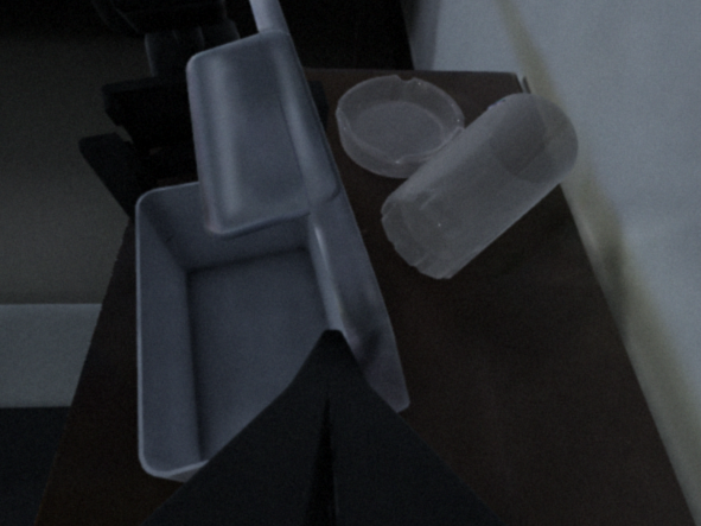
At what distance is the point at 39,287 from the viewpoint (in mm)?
757

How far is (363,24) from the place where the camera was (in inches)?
48.95

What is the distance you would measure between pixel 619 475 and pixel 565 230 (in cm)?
15.7

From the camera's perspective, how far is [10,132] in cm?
95.4

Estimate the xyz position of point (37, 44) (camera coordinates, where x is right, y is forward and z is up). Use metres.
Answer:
(-0.812, 1.128, 0.566)

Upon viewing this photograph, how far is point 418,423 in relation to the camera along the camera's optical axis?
0.234 m

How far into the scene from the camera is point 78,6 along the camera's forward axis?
1.232 meters

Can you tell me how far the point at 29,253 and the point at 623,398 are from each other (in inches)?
36.26

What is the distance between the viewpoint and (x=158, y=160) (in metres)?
0.270

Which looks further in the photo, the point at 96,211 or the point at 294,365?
the point at 96,211

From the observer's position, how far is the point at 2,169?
35.32 inches

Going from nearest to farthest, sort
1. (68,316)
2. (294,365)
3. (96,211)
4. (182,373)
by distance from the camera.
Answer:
(182,373)
(294,365)
(68,316)
(96,211)

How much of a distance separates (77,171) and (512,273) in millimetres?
930

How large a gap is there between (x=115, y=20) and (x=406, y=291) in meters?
0.255

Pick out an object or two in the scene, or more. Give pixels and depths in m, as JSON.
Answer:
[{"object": "clear cylindrical cup", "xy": [451, 221], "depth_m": 0.232}]

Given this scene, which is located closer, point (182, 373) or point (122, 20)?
point (182, 373)

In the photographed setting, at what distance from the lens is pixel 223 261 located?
278 millimetres

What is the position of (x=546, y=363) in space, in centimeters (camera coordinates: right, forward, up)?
(11.5, 25.4, -5.9)
